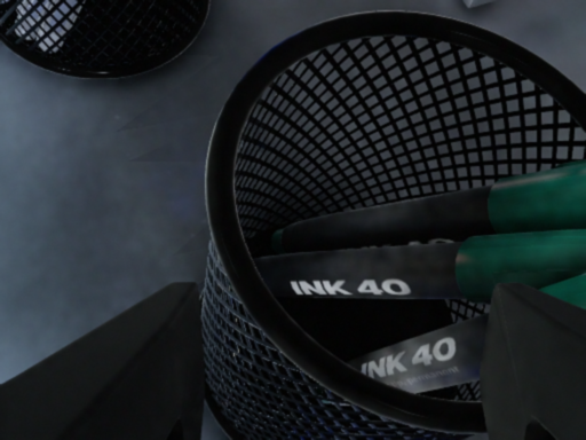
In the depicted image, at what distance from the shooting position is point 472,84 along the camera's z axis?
0.896 ft

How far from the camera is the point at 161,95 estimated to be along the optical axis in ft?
0.80

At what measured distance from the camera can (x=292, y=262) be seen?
0.601 feet

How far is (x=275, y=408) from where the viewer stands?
0.654 ft

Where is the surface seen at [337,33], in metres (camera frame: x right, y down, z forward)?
(0.009, -0.038, 0.141)

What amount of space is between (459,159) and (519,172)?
0.076ft

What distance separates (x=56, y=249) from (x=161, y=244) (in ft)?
0.10

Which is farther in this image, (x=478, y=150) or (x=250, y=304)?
(x=478, y=150)

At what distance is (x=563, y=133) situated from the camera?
10.62 inches

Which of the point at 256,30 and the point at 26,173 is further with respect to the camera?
the point at 256,30

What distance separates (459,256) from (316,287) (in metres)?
0.05

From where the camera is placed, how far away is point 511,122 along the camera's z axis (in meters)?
0.27

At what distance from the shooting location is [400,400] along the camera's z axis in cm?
10.8

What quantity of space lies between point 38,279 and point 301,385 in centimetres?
8.5

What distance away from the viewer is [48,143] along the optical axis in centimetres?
22.9

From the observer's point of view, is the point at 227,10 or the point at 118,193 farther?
the point at 227,10

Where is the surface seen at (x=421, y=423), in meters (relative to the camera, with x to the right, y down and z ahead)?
(0.020, 0.032, 0.108)
